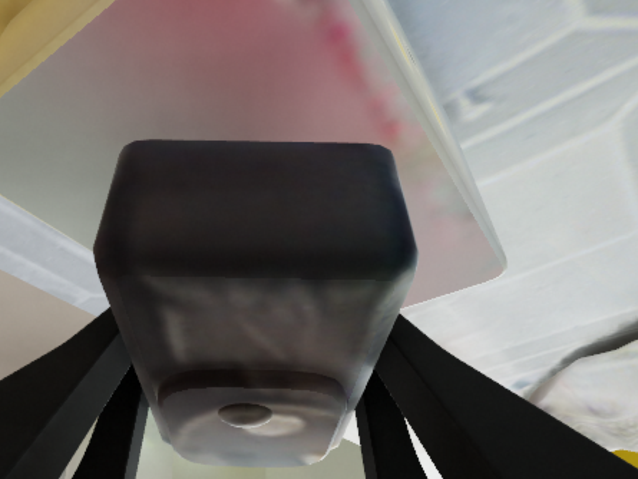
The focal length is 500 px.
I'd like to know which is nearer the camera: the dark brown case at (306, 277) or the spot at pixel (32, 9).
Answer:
The dark brown case at (306, 277).
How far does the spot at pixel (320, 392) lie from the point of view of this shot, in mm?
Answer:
~91mm.
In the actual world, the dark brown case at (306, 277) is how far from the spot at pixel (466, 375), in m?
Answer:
~0.027m.
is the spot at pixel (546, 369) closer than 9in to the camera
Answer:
No.
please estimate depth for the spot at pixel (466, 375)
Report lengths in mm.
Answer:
~74mm.
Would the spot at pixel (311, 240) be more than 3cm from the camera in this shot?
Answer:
Yes.
